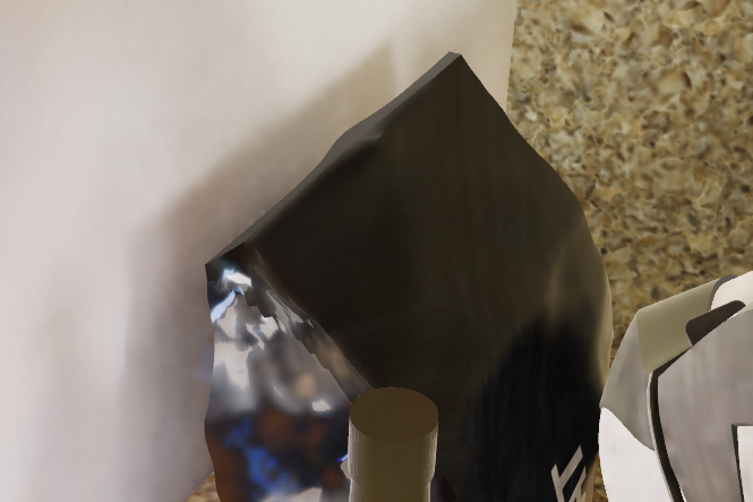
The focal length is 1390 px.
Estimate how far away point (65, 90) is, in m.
0.551
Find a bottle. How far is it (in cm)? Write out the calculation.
Pixel: (387, 441)
Endpoints: (388, 496), (395, 387)
Span in pixels = √((395 - 388)² + (496 - 387)²) = 109 px
Actual span ≈ 4.0 cm
Depth = focal length × actual span / span in pixels = 1390 × 4.0 / 109 = 51.0 cm
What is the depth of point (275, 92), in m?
0.699
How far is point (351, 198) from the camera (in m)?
0.662
